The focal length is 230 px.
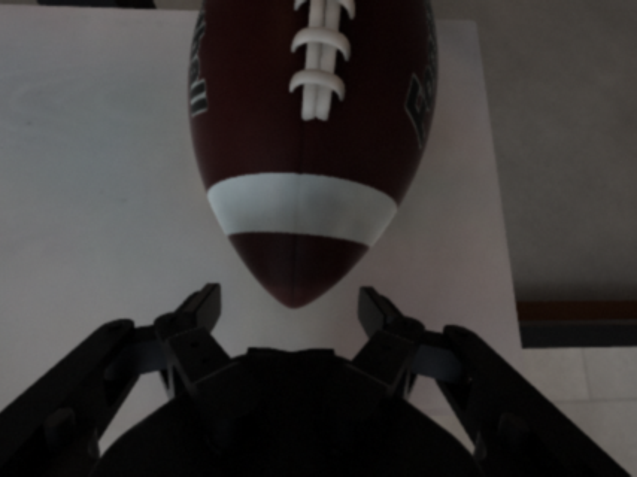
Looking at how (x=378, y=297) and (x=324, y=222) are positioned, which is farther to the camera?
(x=378, y=297)

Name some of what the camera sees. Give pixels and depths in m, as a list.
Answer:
- brown football [306, 93]: 0.083 m

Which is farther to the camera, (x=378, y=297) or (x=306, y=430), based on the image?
(x=378, y=297)

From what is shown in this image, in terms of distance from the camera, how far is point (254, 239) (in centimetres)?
10.7

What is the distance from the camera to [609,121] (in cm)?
126.4

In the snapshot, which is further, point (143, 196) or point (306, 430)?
point (143, 196)

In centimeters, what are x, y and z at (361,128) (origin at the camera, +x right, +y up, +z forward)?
(1.5, 4.2, 9.2)

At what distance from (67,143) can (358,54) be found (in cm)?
28.3

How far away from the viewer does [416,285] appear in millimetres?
230

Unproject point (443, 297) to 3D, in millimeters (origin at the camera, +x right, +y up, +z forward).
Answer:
(113, -55, 232)

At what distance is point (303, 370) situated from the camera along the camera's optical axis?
7.3 centimetres

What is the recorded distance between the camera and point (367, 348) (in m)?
0.077

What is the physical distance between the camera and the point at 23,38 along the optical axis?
206 mm

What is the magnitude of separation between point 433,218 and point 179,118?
0.271 metres

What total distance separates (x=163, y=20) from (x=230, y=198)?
0.282 m

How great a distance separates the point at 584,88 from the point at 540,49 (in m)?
0.276

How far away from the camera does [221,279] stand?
0.203 m

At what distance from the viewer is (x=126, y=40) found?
0.222 meters
